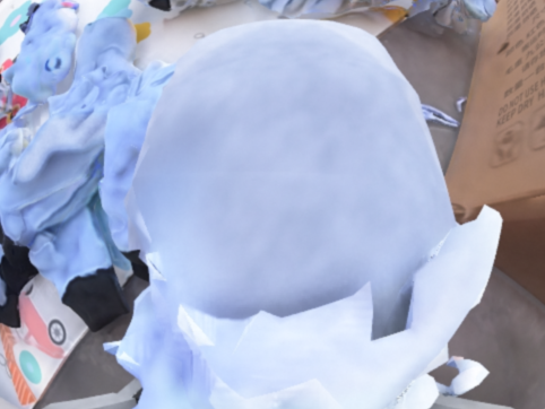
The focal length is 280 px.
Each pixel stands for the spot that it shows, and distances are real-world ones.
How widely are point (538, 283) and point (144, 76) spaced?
557mm

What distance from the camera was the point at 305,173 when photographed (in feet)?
0.167

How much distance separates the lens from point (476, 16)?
0.264 meters

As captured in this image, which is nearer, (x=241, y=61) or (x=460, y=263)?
(x=460, y=263)

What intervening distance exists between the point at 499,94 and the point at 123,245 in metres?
0.462

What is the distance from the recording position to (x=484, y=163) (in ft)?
0.776

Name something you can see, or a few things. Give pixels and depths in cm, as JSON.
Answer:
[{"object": "light blue cloth", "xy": [102, 40], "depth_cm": 31.3}, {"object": "light blue glove", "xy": [337, 342], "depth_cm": 2.9}]

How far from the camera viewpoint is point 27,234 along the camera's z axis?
0.242 meters

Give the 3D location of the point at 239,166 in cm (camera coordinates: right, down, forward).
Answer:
(-0.6, -0.7, 5.2)

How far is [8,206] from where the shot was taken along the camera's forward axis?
22.3 centimetres

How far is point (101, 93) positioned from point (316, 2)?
0.292m

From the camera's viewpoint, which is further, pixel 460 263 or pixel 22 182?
pixel 22 182

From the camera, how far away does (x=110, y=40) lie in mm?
315

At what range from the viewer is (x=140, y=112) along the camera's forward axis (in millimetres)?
231

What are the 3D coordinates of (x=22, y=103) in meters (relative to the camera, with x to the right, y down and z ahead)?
(-0.471, -0.200, 0.362)

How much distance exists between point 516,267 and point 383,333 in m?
0.358

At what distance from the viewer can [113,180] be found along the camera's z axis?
9.62 inches

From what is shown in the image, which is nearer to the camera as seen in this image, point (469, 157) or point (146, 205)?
point (146, 205)
